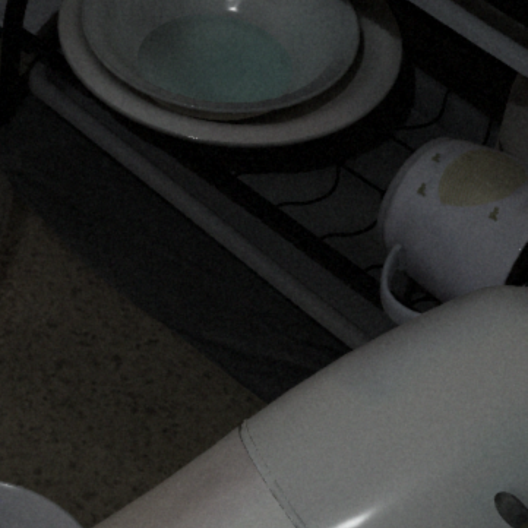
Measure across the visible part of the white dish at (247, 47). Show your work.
Actual size: about 18.5 cm
Edges: (82, 27), (359, 27)
Size in the image = 359 - 82 = 277 px
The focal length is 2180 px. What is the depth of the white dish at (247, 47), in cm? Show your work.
Depth = focal length * actual size / size in the image = 2180 * 18.5 / 277 = 145.6 cm
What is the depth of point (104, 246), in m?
1.443
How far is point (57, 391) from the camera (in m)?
1.359
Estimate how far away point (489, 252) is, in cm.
126.7
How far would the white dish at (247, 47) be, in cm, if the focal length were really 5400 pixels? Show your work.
Depth = focal length * actual size / size in the image = 5400 * 18.5 / 277 = 360.6 cm
